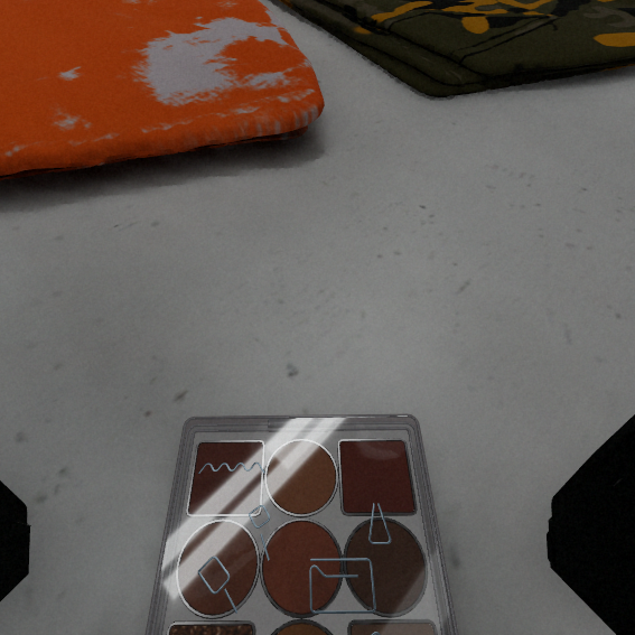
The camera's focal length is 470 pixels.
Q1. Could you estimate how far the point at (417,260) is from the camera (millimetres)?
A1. 181

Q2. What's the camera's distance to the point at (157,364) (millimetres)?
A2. 154

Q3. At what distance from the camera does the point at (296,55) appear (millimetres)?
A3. 235

